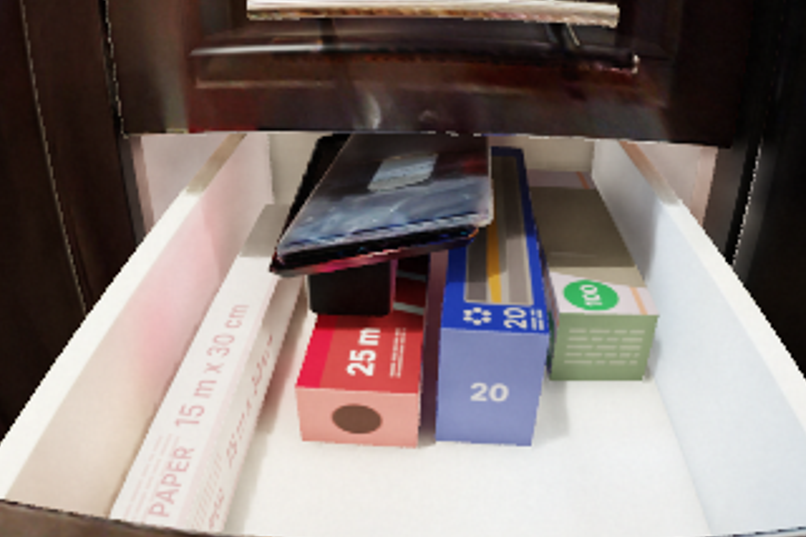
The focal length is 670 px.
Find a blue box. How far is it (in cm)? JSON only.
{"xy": [512, 308], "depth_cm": 35.2}
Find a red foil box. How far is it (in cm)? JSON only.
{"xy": [336, 394], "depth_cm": 35.7}
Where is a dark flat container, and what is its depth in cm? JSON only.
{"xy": [348, 223], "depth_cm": 38.6}
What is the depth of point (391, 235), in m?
0.370
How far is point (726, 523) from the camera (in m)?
0.294
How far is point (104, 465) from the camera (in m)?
0.289
